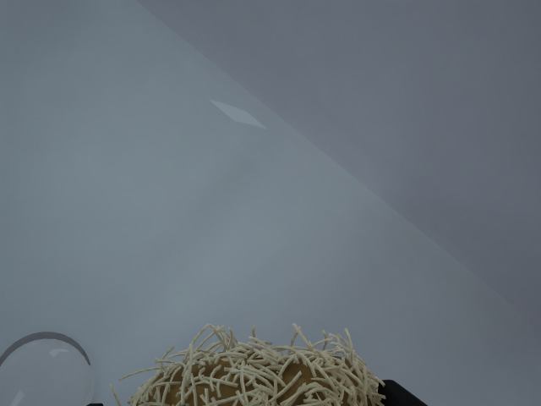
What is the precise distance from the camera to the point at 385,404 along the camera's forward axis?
0.330 ft

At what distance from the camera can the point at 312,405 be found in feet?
0.274

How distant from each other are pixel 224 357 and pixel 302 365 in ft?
0.047

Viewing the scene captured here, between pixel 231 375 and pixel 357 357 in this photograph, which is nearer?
pixel 231 375

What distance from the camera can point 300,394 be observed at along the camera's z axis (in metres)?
0.086

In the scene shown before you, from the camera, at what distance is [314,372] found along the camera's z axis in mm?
90

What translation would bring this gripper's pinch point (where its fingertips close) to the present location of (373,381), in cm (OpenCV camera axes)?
(2.9, -0.5, 0.6)

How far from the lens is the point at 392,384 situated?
10.2 centimetres

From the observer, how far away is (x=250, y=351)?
91 mm

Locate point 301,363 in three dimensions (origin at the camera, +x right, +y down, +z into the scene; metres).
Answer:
(0.006, 0.030, 0.093)

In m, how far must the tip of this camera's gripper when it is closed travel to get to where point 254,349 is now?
0.022

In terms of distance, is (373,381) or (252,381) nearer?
(252,381)

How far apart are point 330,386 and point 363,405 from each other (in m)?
0.010

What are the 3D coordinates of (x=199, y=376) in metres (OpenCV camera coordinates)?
(-0.012, 0.030, 0.086)

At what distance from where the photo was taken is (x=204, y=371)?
0.088 meters

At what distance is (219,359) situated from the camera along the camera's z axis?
9.1cm

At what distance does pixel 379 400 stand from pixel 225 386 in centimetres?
3.7

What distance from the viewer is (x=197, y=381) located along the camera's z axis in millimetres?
85

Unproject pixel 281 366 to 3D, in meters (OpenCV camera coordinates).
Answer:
(0.002, 0.030, 0.092)

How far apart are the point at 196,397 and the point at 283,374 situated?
0.054 ft
